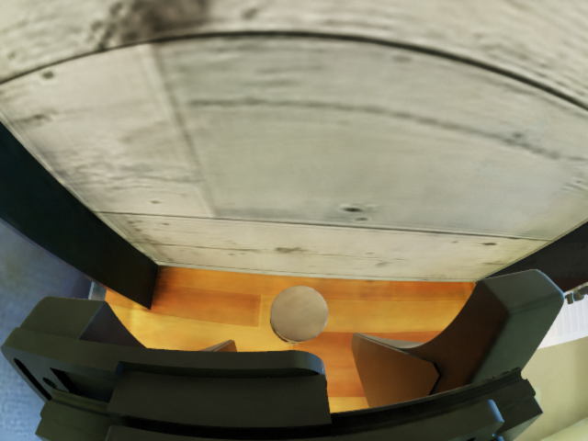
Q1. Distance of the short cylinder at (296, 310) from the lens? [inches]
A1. 5.5

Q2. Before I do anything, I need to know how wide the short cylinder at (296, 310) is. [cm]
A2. 2.8

